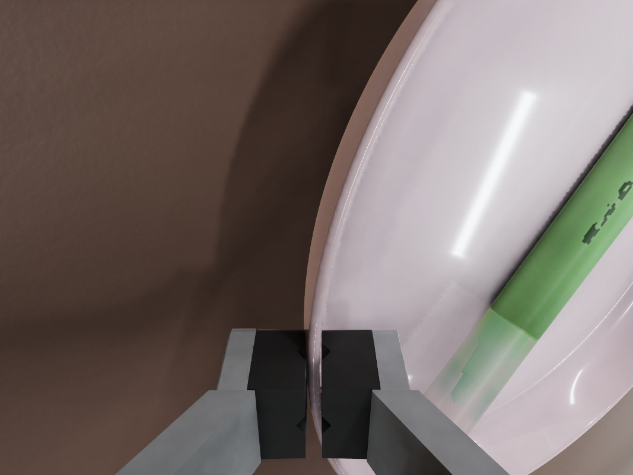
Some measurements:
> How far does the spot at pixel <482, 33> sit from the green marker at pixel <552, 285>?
7.0 cm
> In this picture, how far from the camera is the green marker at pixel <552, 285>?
13.2 cm
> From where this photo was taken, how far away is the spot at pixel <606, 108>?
13.1 cm
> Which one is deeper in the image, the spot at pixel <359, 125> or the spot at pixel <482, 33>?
The spot at pixel <482, 33>
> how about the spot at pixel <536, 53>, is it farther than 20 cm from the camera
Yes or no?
No
